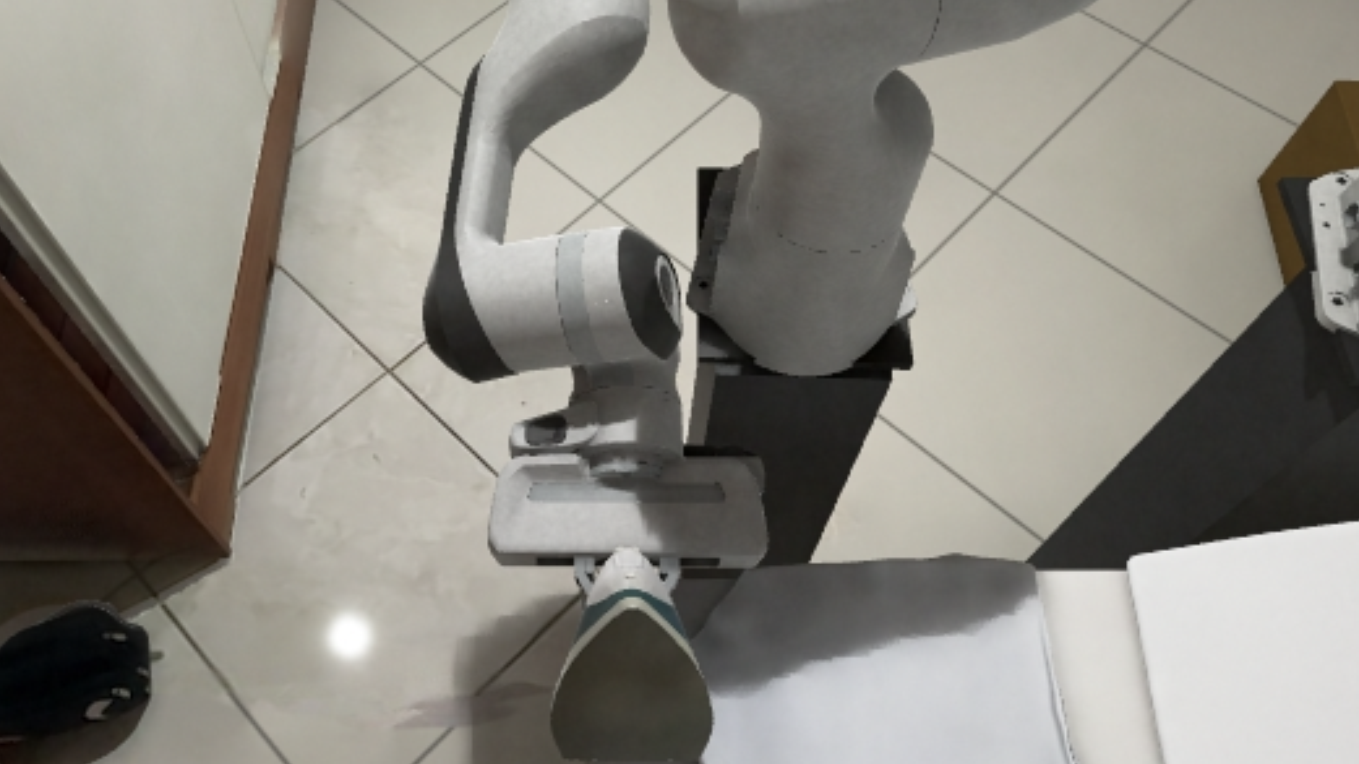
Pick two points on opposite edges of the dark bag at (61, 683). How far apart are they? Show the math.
Actual span ≈ 23.3 cm
Edge pixels: (31, 626), (101, 757)
Apparent span = √((101 − 31)² + (757 − 626)²) = 149 px
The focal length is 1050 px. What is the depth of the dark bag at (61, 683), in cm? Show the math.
Depth = focal length × actual span / apparent span = 1050 × 23.3 / 149 = 164.2 cm
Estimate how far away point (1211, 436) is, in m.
1.027
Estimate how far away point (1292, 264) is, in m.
2.010
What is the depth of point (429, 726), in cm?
170.2
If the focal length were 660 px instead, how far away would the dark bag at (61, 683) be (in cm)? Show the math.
Depth = focal length × actual span / apparent span = 660 × 23.3 / 149 = 103.2 cm
